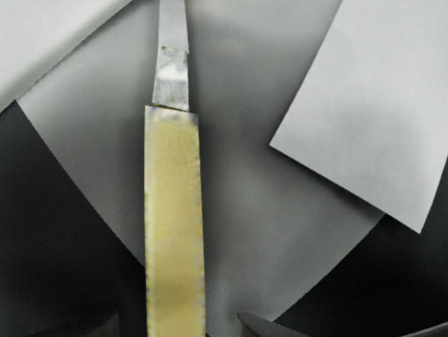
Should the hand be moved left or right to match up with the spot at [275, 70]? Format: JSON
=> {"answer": "right"}
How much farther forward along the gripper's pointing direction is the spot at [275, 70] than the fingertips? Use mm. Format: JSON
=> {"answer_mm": 7}
